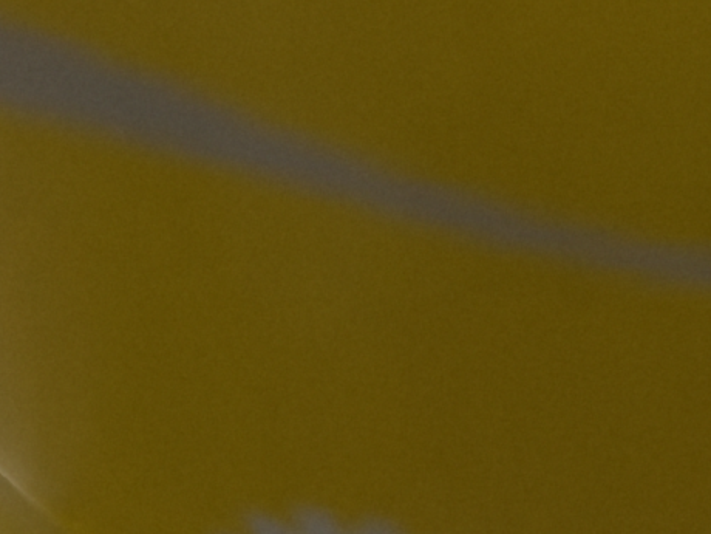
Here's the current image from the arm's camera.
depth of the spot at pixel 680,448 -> 32 mm
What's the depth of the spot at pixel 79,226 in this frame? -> 33 mm
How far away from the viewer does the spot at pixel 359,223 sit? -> 30 mm
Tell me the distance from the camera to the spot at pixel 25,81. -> 32 mm
